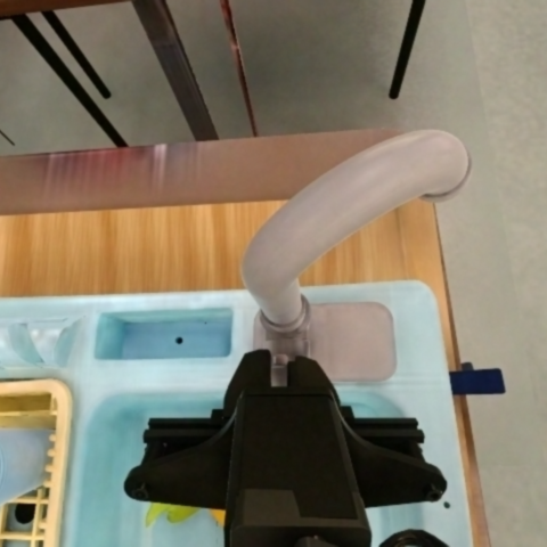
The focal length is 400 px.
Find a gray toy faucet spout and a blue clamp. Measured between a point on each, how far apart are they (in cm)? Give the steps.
Gray toy faucet spout: pixel (407, 156), depth ≈ 11.0 cm
Blue clamp: pixel (470, 380), depth ≈ 27.9 cm
Gap in the image plane ≈ 14.7 cm
Depth gap = 27.9 - 11.0 = 16.9 cm
Straight-line distance = sqrt(gap in the image plane^2 + depth gap^2) = sqrt(14.7^2 + 16.9^2) = 22.4 cm
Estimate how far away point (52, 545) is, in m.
0.239
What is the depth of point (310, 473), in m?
0.090
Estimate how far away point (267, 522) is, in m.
0.079
